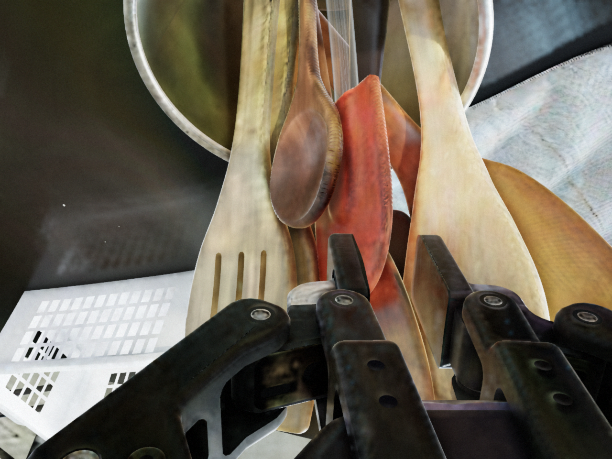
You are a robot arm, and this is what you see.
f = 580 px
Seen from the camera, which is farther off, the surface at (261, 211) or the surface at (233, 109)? surface at (233, 109)
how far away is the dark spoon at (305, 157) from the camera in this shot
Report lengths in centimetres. 24.7
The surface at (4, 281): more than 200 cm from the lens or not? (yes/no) no
